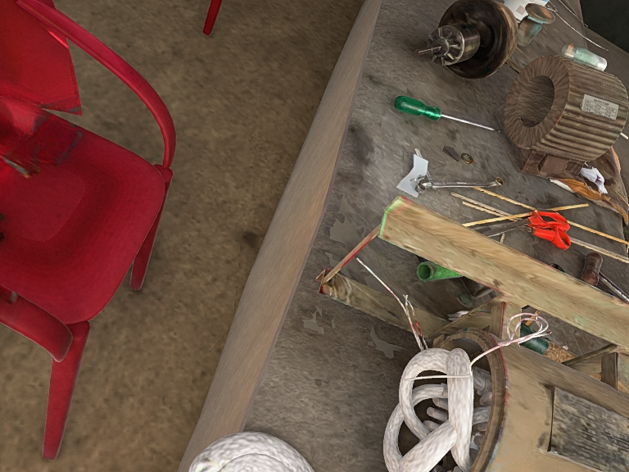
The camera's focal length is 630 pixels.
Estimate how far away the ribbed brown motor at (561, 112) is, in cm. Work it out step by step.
Physical span ≈ 23.3 cm
Edge pixels: (526, 64), (594, 158)
Span in pixels = √((594 - 526)² + (158 - 64)²) = 116 px
Distance from the camera = focal length · physical span / span in pixels = 630 · 23.3 / 116 = 126.5 cm
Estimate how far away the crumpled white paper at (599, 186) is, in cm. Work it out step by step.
Physical span ≈ 8.2 cm
Edge pixels: (585, 168), (609, 199)
Span in pixels = √((609 - 585)² + (199 - 168)²) = 39 px
Distance from the camera = focal length · physical span / span in pixels = 630 · 8.2 / 39 = 132.5 cm
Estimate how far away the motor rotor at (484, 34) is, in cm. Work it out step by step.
Physical span ≈ 16.7 cm
Edge pixels: (455, 2), (506, 59)
Span in pixels = √((506 - 455)² + (59 - 2)²) = 76 px
Distance from the camera = focal length · physical span / span in pixels = 630 · 16.7 / 76 = 138.4 cm
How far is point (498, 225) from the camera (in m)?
1.105
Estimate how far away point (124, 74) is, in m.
1.242
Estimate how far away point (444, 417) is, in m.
0.704
